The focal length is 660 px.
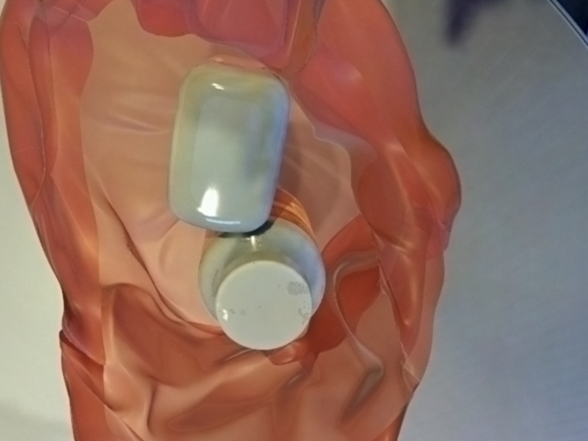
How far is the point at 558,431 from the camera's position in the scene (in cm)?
40.8

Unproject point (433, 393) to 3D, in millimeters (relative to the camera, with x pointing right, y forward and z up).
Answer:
(84, 393, -105)

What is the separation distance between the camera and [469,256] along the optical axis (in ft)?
1.209

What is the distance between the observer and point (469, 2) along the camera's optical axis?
0.329 m

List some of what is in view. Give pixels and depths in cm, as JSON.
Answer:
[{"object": "rounded block", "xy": [221, 153], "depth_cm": 24.0}]

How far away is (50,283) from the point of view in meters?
0.354

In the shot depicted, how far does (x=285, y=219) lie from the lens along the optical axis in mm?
287

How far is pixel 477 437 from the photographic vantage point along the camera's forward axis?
1.329 feet

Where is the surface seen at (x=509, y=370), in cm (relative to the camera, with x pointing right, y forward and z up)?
(12.9, 39.2, -9.0)

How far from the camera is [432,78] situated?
338 millimetres

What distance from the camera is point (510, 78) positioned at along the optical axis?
1.120ft
